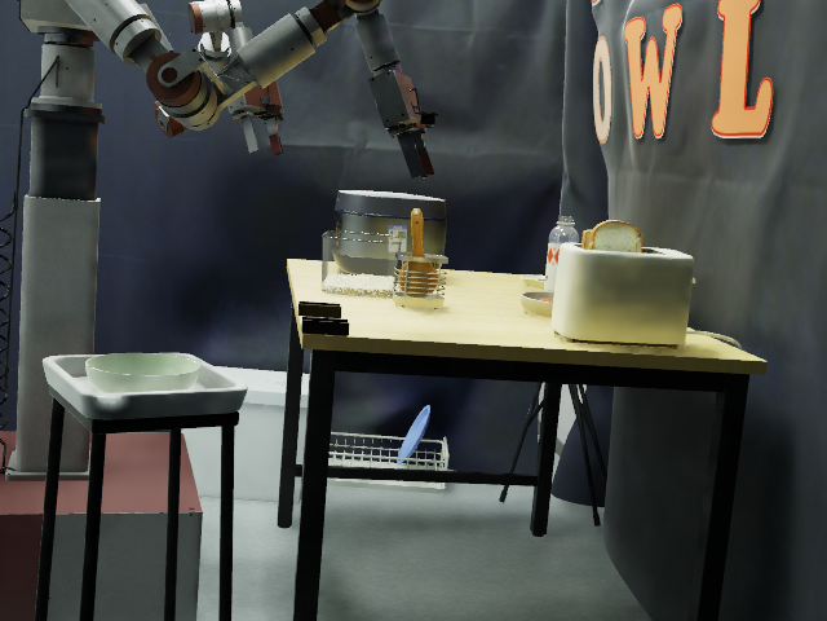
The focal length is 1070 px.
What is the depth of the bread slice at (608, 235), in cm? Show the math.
Real size ≈ 9.1 cm
Opposite edges: (590, 234), (641, 237)
Size in the image = √((641 - 590)² + (237 - 234)²) = 51 px
Depth = focal length × real size / size in the image = 1070 × 9.1 / 51 = 190.9 cm
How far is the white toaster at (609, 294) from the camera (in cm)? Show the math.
Real size ≈ 23.1 cm
Opposite edges: (554, 291), (689, 299)
Size in the image = √((689 - 554)² + (299 - 291)²) = 135 px
Depth = focal length × real size / size in the image = 1070 × 23.1 / 135 = 183.1 cm
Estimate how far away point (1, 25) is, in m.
3.082
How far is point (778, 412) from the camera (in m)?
1.888
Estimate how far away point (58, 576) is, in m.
2.006
